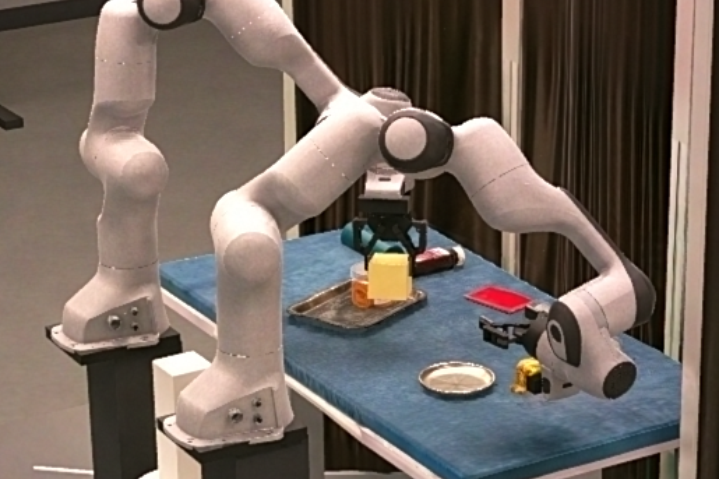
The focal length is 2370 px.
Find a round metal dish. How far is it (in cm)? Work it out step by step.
Location: (433, 379)
Endpoints: (419, 379), (494, 379)
Apparent size = 494 − 419 = 75 px
Actual size ≈ 13.3 cm
Distance from the camera = focal length × actual size ÷ apparent size = 2370 × 13.3 ÷ 75 = 420.3 cm
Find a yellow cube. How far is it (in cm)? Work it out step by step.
Location: (387, 284)
Endpoints: (389, 300), (391, 254)
Apparent size = √((391 − 389)² + (300 − 254)²) = 46 px
Actual size ≈ 8.7 cm
Distance from the camera = focal length × actual size ÷ apparent size = 2370 × 8.7 ÷ 46 = 448.2 cm
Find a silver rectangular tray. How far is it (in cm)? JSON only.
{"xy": [341, 314], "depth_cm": 454.7}
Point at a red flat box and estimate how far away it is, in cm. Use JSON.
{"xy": [493, 298], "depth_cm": 459.1}
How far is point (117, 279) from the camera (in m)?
4.386
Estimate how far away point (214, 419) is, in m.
3.967
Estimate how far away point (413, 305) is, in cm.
458.8
